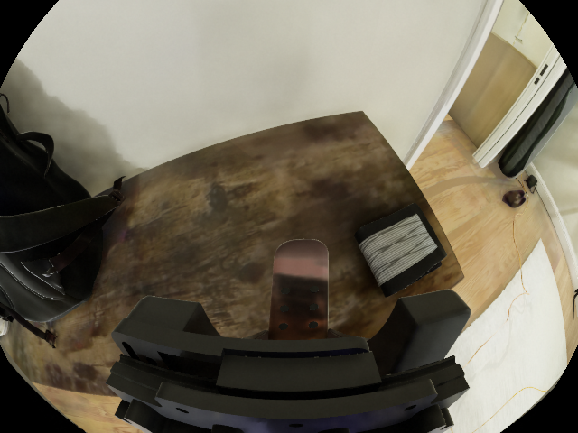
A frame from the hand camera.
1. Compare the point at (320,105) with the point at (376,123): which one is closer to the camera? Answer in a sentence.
Depth-wise, of the point at (320,105) and the point at (376,123), the nearer is the point at (320,105).
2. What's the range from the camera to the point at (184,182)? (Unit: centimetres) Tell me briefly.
The camera depth at the point at (184,182) is 30.4 cm.
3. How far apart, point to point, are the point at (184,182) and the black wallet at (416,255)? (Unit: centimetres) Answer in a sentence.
Measured point to point, the point at (184,182) and the black wallet at (416,255) are 33.6 cm apart.
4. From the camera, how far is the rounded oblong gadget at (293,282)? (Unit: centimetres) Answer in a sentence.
From where the picture was taken, the rounded oblong gadget at (293,282) is about 15.3 cm away.
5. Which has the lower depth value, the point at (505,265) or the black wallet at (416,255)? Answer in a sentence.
The point at (505,265) and the black wallet at (416,255) differ in depth, and the closer of them is the black wallet at (416,255).
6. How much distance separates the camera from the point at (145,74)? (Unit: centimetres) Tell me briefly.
The depth of the point at (145,74) is 20.0 cm.
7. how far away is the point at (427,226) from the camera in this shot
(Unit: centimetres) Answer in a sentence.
The camera is separated from the point at (427,226) by 25.6 cm.
